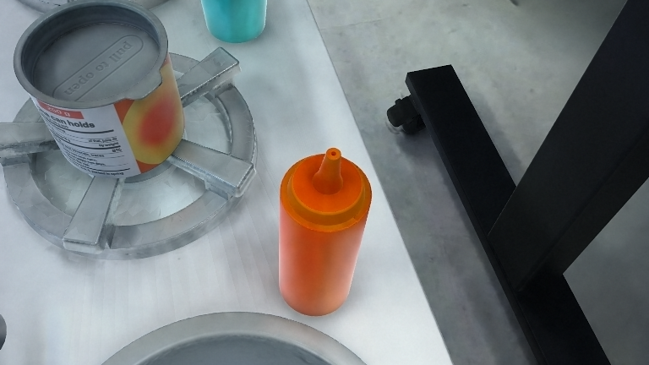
Q1. distance from camera to the orange-red squeeze bottle at (321, 248) in centimetres? Format: JSON
A1. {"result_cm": 23.9}

Q2. distance from camera to the peach can at (156, 124) in centimetres? Format: JSON
A2. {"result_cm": 29.0}

Q3. distance from camera to the point at (29, 274) in centimetres? Format: JSON
A3. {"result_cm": 30.3}

Q4. distance from camera to the point at (350, 311) in centimetres? Format: JSON
A4. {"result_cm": 30.3}

Q5. distance from camera to the point at (24, 141) in centimetres? Format: JSON
A5. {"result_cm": 31.4}

Q6. distance from camera to the point at (47, 291) in centimetres? Format: JSON
A6. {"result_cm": 29.9}

Q7. Tell me the distance from the camera to the point at (332, 313). [centimetres] Format: JSON
A7. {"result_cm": 30.2}

Q8. Tell me the distance between the orange-red squeeze bottle at (321, 248) and the peach can at (156, 124). [centimetres] Format: JSON
A8. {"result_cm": 10.5}

